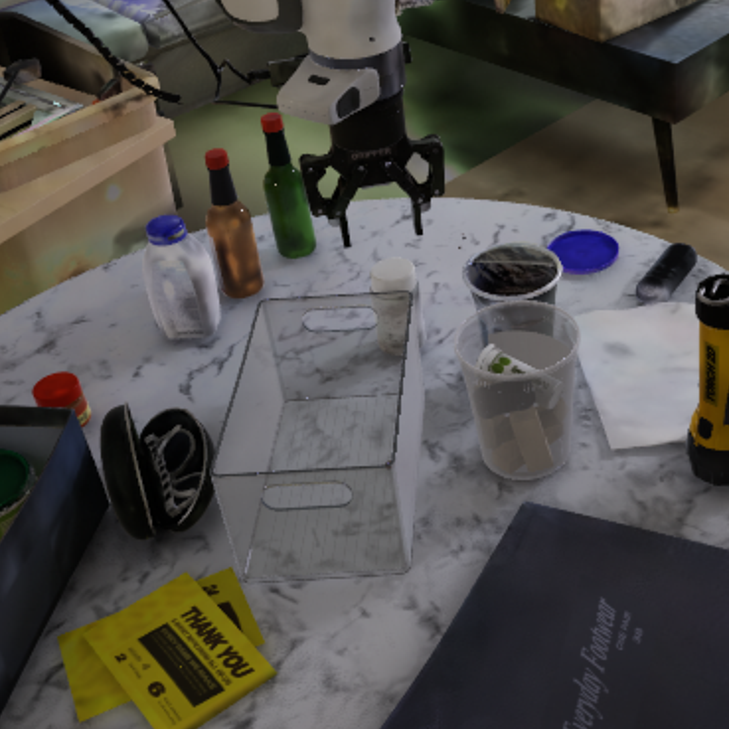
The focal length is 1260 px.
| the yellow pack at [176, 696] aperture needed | 9.5 centimeters |
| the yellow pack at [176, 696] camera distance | 99.6 centimeters |
